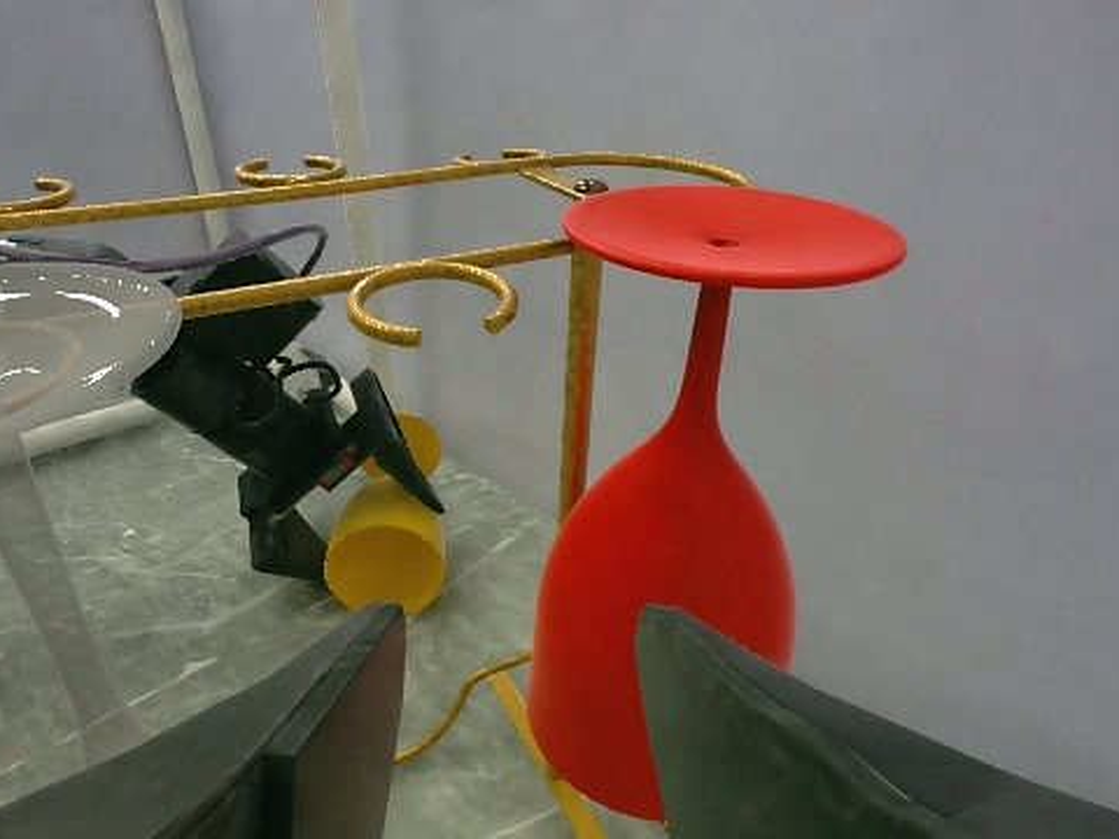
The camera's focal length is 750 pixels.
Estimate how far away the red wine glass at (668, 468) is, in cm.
21.3
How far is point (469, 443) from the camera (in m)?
0.699
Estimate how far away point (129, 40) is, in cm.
81.7
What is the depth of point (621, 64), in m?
0.433
